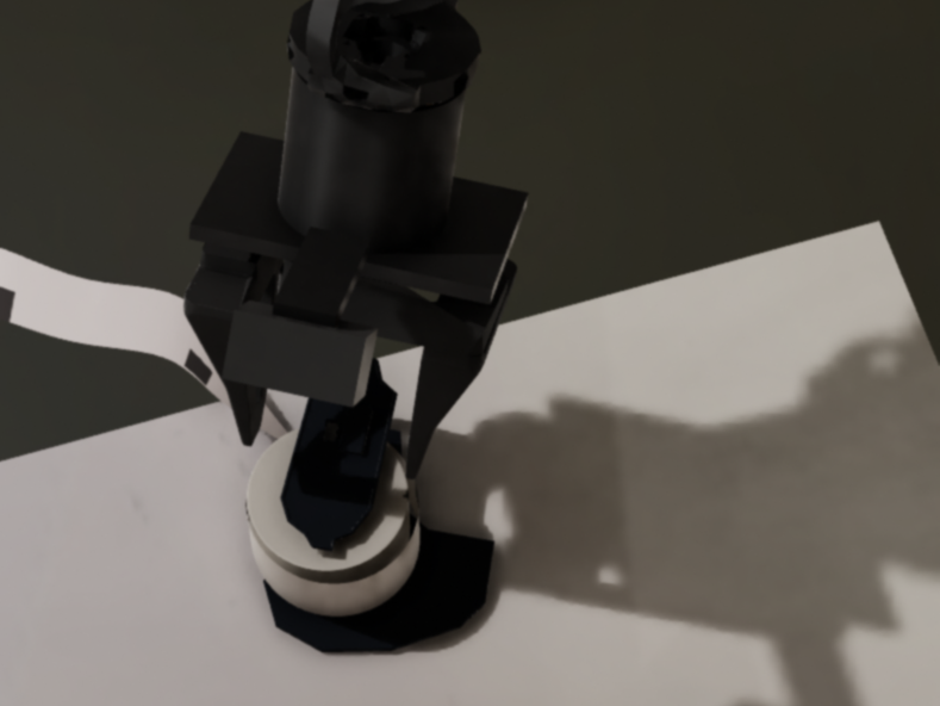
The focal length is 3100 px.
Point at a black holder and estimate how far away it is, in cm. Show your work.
Position in the image: (352, 522)
Edges: (307, 402), (410, 644)
Size in pixels = √((410 − 307)² + (644 − 402)²) = 263 px
Physical size ≈ 9.6 cm
Distance = focal length × physical size ÷ size in pixels = 3100 × 9.6 ÷ 263 = 113.2 cm
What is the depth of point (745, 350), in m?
1.174
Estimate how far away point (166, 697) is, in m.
1.125
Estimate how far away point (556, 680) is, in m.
1.122
